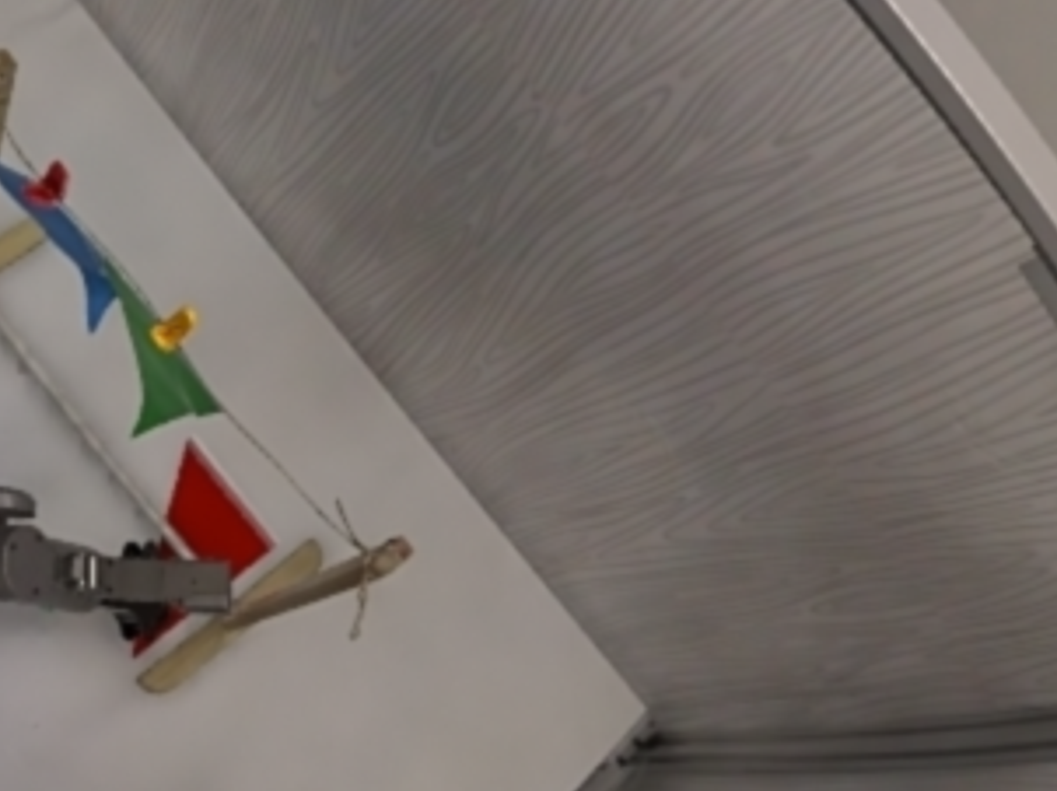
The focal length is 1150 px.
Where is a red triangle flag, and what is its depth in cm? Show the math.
Position in the image: (208, 519)
Opposite edges: (178, 476), (251, 566)
Apparent span = sqrt((251 - 178)^2 + (566 - 476)^2) = 116 px
Actual span ≈ 11.3 cm
Distance = focal length * actual span / apparent span = 1150 * 11.3 / 116 = 112.0 cm
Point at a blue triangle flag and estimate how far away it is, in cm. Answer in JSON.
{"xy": [75, 246], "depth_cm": 78.6}
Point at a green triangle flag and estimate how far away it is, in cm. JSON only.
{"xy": [180, 390], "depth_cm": 77.1}
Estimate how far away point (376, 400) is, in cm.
119.6
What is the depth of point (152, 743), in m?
0.981
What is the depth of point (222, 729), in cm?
100.8
